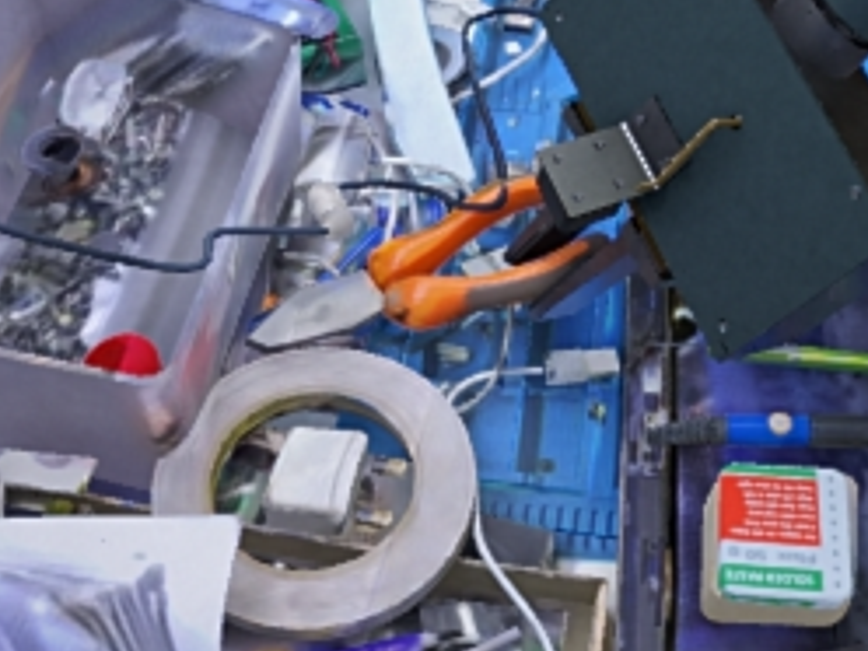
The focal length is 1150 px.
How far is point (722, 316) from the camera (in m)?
0.379
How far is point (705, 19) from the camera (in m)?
0.369
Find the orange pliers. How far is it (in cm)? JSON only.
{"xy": [365, 295], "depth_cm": 46.7}
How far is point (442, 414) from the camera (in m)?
0.440
